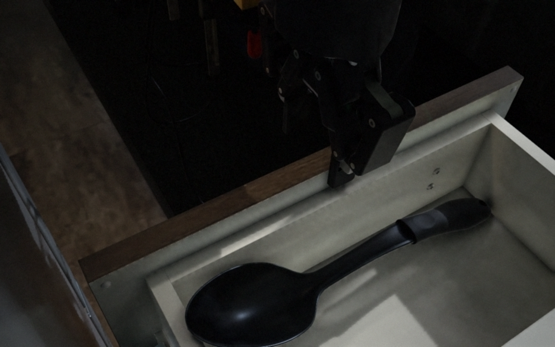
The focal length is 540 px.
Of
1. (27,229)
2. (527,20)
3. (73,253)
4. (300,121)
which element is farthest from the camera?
(527,20)

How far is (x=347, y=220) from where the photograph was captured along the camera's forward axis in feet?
1.427

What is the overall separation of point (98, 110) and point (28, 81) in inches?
10.64

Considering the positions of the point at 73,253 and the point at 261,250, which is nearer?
the point at 261,250

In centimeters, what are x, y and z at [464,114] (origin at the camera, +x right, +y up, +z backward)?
(15.6, 4.9, -44.7)

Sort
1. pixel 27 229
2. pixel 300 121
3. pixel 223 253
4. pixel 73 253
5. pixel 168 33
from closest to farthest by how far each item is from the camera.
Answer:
1. pixel 27 229
2. pixel 223 253
3. pixel 300 121
4. pixel 73 253
5. pixel 168 33

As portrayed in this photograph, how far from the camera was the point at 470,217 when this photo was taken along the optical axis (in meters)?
0.463

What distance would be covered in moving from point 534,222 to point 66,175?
1243 mm

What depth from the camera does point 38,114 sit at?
1.567m

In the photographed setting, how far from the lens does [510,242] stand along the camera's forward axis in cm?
48.0

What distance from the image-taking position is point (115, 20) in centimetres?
185.6

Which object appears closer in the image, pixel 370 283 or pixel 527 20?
pixel 370 283

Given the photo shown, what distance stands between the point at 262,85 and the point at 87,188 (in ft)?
1.985

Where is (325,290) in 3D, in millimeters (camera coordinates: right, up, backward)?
(40, -97, -445)

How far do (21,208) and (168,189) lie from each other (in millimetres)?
1084

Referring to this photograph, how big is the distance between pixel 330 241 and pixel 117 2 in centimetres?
162.4

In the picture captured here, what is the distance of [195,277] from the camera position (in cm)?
36.5

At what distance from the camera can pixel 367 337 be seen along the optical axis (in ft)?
1.379

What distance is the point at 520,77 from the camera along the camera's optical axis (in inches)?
18.16

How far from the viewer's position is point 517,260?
0.468 meters

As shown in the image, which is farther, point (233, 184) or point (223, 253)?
point (233, 184)

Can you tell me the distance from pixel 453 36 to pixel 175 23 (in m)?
0.922

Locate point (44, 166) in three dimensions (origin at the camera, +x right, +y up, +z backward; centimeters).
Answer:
(-62.8, 1.9, -144.4)
